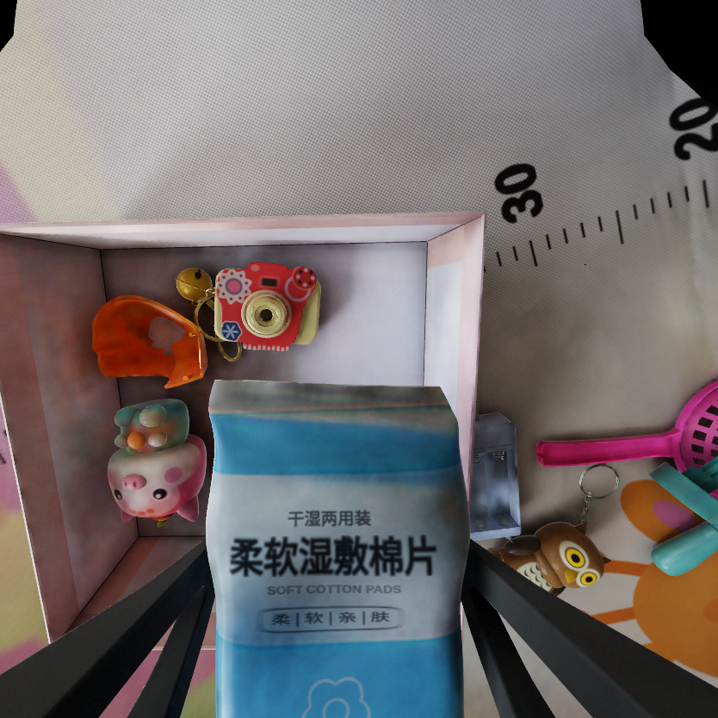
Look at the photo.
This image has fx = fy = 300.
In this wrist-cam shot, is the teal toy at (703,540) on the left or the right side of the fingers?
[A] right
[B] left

[A] right

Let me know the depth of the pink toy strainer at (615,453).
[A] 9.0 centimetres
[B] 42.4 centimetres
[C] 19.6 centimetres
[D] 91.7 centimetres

[C] 19.6 centimetres

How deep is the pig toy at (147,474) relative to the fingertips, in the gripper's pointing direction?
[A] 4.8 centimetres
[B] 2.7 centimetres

[A] 4.8 centimetres

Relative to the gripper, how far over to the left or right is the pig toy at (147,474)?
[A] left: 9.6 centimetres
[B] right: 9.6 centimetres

[A] left: 9.6 centimetres

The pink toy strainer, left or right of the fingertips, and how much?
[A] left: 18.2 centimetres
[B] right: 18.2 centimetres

[B] right: 18.2 centimetres

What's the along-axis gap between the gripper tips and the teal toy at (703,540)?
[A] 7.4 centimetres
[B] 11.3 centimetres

[A] 7.4 centimetres

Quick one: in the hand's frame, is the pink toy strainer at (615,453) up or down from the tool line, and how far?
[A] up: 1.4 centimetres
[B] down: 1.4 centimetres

[B] down: 1.4 centimetres

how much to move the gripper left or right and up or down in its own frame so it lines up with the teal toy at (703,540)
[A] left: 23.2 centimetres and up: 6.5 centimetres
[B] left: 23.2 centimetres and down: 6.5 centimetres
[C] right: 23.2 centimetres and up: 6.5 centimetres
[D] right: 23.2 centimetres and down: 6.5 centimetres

[D] right: 23.2 centimetres and down: 6.5 centimetres

